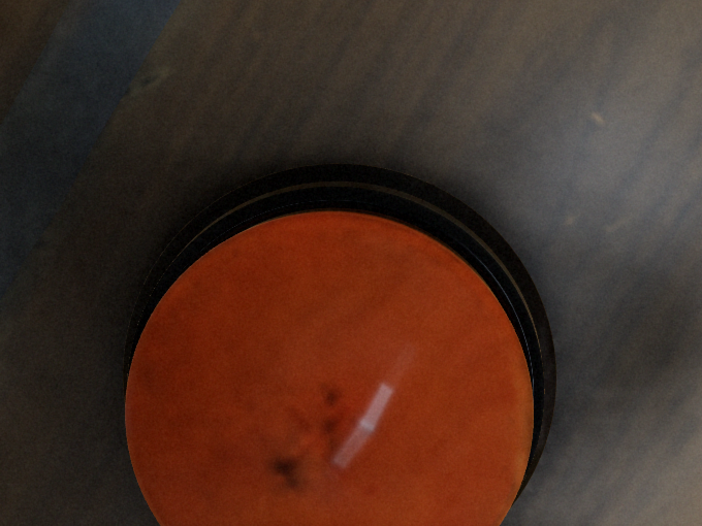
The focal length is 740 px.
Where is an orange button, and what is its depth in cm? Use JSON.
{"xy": [266, 329], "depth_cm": 12.0}
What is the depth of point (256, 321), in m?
0.12
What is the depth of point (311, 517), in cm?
12.0
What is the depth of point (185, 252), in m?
0.14
